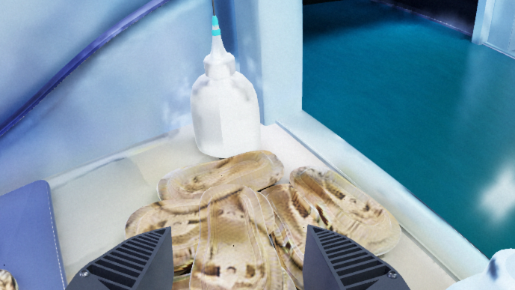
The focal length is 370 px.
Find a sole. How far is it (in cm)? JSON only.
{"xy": [240, 250], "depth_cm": 18.3}
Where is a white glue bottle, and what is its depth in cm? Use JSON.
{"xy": [230, 97], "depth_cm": 24.2}
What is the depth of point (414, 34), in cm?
49.6
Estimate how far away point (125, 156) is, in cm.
29.0
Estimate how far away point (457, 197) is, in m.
0.230
